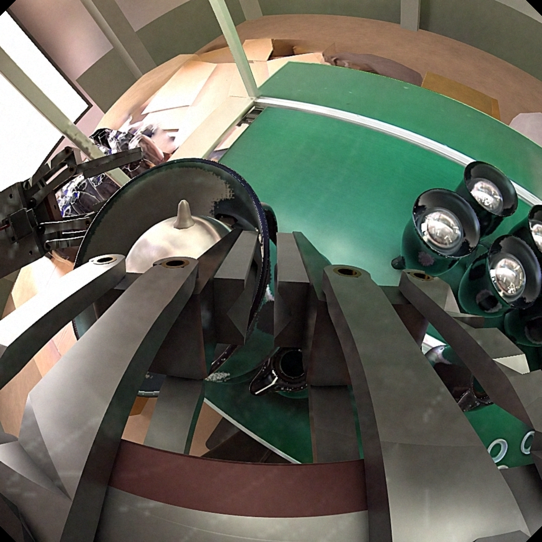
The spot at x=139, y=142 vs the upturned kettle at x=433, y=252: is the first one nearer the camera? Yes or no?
no
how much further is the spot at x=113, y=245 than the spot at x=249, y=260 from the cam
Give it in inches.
3.1in
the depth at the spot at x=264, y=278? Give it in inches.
3.9in
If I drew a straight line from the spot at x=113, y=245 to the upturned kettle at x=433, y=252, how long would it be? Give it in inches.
16.2in
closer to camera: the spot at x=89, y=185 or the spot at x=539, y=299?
the spot at x=539, y=299
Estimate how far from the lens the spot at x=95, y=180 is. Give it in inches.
39.0in
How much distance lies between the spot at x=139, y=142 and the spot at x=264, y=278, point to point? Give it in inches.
49.6in
